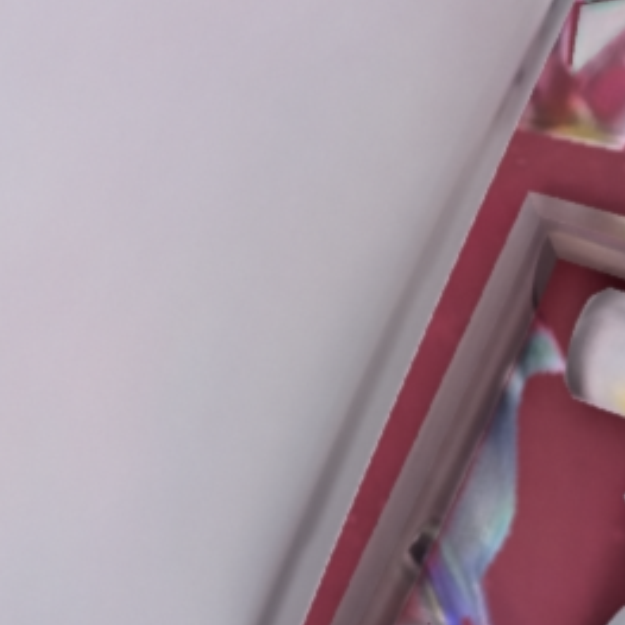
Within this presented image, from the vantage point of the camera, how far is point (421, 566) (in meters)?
0.161

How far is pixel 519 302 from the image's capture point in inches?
6.49

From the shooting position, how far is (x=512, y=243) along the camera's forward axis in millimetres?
165

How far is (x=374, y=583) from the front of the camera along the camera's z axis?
0.479 feet

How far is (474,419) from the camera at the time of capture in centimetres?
16.2

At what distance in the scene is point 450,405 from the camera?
0.155 m

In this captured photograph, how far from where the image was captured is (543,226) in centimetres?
16.5

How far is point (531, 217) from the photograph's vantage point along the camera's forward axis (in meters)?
0.165

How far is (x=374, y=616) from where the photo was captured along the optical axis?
0.149m
